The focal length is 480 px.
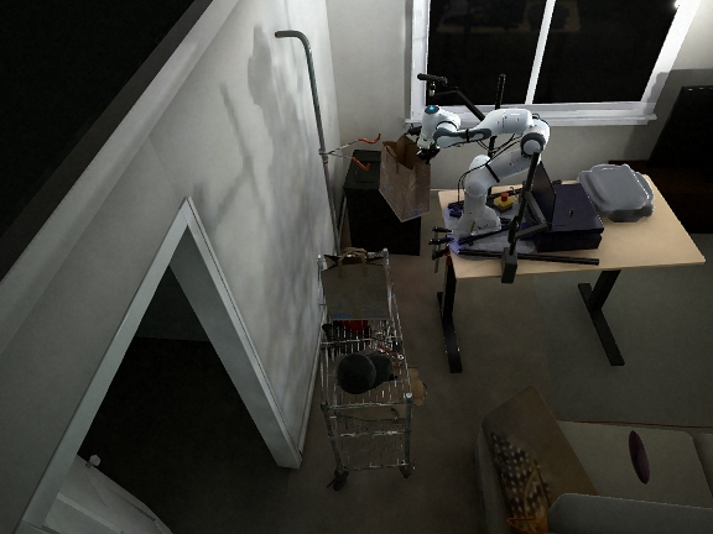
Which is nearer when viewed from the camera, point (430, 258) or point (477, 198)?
point (477, 198)

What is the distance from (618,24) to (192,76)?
119.52 inches

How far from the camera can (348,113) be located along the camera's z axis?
393.6 centimetres

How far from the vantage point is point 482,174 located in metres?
2.360

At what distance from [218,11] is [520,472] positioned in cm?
225.8

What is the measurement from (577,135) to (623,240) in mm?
1612

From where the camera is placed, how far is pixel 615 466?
2.400 metres

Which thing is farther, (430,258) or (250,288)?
(430,258)

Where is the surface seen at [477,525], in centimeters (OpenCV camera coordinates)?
(65.8, 142.0, 268.5)

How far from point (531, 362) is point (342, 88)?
245.9cm

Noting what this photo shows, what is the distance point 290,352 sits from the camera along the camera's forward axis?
2.681 metres

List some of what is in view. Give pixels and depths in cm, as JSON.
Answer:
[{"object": "brown paper bag", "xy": [370, 300], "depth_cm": 233.2}, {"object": "wire rack", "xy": [339, 475], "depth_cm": 273.0}]

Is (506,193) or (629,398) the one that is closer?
(506,193)

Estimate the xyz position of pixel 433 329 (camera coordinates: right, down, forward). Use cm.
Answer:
(55.9, 45.4, 354.4)

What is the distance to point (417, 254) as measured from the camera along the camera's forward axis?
4012 millimetres

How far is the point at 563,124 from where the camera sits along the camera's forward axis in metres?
3.814

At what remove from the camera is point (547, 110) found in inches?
147.24

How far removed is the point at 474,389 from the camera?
10.542 ft
